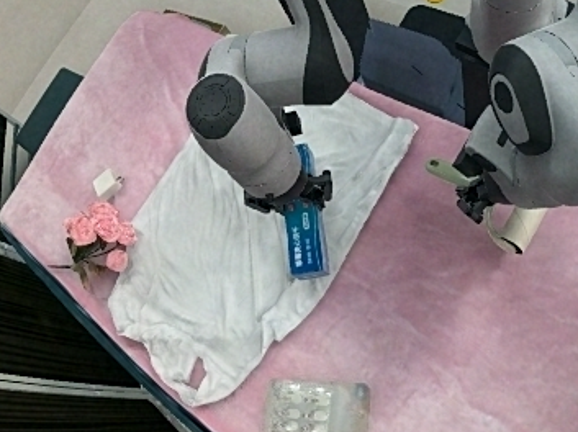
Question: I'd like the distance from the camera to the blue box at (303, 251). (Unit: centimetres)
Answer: approx. 76.5 cm

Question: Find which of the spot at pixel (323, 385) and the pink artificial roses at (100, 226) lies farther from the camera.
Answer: the pink artificial roses at (100, 226)

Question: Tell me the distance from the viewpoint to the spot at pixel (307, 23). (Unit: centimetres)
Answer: approx. 52.2 cm

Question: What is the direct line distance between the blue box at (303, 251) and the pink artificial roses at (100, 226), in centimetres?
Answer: approx. 40.1 cm

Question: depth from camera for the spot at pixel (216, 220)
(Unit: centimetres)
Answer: approx. 92.9 cm

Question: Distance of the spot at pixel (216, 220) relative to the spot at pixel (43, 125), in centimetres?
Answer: approx. 106.1 cm

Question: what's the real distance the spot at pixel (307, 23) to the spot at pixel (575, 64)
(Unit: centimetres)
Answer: approx. 28.3 cm

